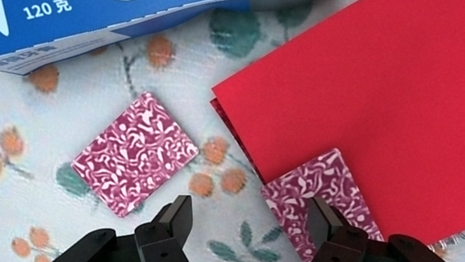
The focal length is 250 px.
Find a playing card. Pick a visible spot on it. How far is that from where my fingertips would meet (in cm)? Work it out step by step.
Where the fingertips would meet: pixel (249, 210), depth: about 15.3 cm
Playing card: pixel (142, 160), depth: about 18.9 cm
Forward = object depth - fingertip depth = 18.9 - 15.3 = 3.6 cm
Right of the fingertips: about -7.9 cm
Down from the fingertips: about -3.1 cm
Total distance = sqrt(forward^2 + right^2 + down^2) = sqrt(3.6^2 + (-7.9)^2 + (-3.1)^2) = 9.2 cm
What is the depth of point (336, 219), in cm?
11.8
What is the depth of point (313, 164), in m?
0.163
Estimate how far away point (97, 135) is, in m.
0.193
